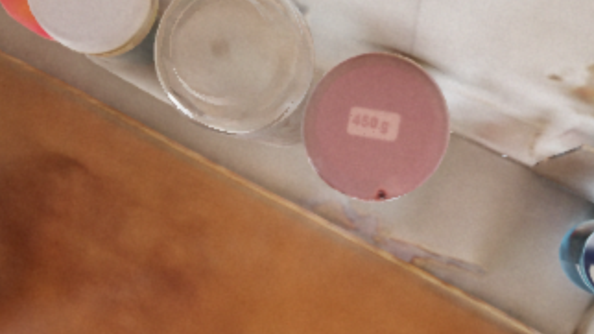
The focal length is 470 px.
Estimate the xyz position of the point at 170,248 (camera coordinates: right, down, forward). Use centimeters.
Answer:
(-10.8, 7.2, 40.5)

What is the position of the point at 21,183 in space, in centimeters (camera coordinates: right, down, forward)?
(-25.0, 1.7, 43.6)

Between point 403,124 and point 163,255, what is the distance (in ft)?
0.806

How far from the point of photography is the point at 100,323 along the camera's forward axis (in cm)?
40.9

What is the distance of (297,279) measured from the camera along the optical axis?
382 mm

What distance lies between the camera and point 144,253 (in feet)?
1.339

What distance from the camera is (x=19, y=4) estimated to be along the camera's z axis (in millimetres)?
319

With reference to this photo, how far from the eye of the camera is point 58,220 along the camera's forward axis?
0.426 m

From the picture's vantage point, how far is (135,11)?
0.254 meters

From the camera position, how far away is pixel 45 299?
1.381 feet

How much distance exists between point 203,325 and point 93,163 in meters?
0.174

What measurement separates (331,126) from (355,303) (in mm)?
169

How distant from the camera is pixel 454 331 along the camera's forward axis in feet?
1.167

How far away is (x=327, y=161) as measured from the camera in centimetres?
27.1

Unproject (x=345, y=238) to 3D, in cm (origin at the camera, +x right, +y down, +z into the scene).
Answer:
(4.1, 6.0, 37.9)

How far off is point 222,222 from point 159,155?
81mm

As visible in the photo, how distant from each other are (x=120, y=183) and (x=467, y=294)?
0.310 meters
